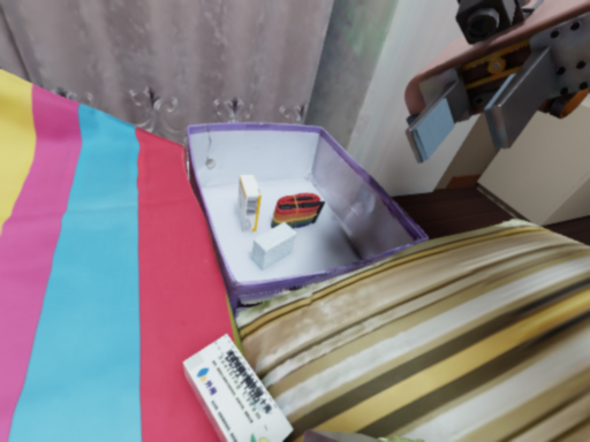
The white foam block at 282,238 sits 39.1 centimetres from the camera.
The nearer to the camera, of the white rectangular pack at 244,212 and the point at 403,206, is the white rectangular pack at 244,212.
Between the point at 569,218 and the point at 451,28, the greater distance from the camera belongs to the point at 569,218.
